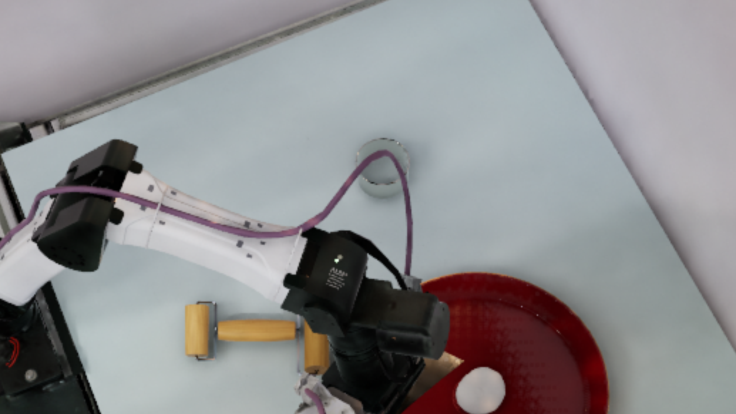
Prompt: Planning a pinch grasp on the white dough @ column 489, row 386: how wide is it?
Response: 0.06 m

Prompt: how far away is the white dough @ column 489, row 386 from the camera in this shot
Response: 1.63 m

